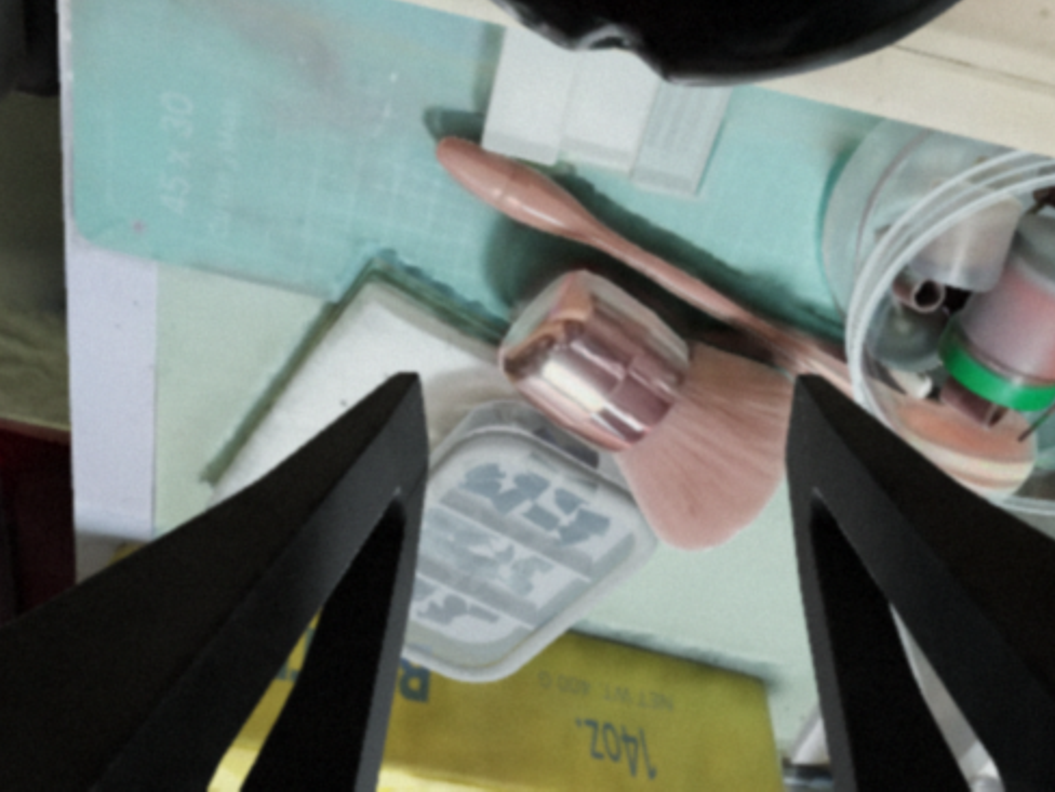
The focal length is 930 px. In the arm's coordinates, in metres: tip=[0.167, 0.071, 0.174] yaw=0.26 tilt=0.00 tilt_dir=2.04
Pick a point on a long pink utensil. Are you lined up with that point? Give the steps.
Long pink utensil: at (558, 217)
Where the gripper would land: (608, 82)
Gap right in the picture ≈ -0.012 m
Gap up in the picture ≈ -0.034 m
Picture right, in the arm's axes = (cos(yaw), sin(yaw)) = (cos(0.26), sin(0.26)) = (0.966, 0.257)
Picture up, in the arm's axes = (-sin(yaw), cos(yaw)) = (-0.257, 0.966)
Move = gap right × picture right + gap up × picture up = -0.012 × (0.966, 0.257) + (-0.034) × (-0.257, 0.966) = (-0.003, -0.036) m
Target = tip + move = (0.167, 0.071) + (-0.003, -0.036) = (0.164, 0.035) m
Length of the move = √((-0.003)² + (-0.036)²) = 0.036 m
Lined up (within 0.02 m)? 0.036 ≥ 0.02, so no
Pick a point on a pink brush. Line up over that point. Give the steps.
Pink brush: at (727, 453)
Where the gripper would land: (608, 82)
Gap right in the picture ≈ 0.030 m
Gap up in the picture ≈ -0.082 m
Picture right, in the arm's axes = (cos(yaw), sin(yaw)) = (cos(0.26), sin(0.26)) = (0.966, 0.257)
Picture up, in the arm's axes = (-sin(yaw), cos(yaw)) = (-0.257, 0.966)
Move = gap right × picture right + gap up × picture up = 0.030 × (0.966, 0.257) + (-0.082) × (-0.257, 0.966) = (0.050, -0.072) m
Target = tip + move = (0.167, 0.071) + (0.050, -0.072) = (0.217, -0.001) m
Length of the move = √(0.050² + (-0.072)²) = 0.088 m
Lined up before moving (within 0.02 m)? 0.088 ≥ 0.02, so no
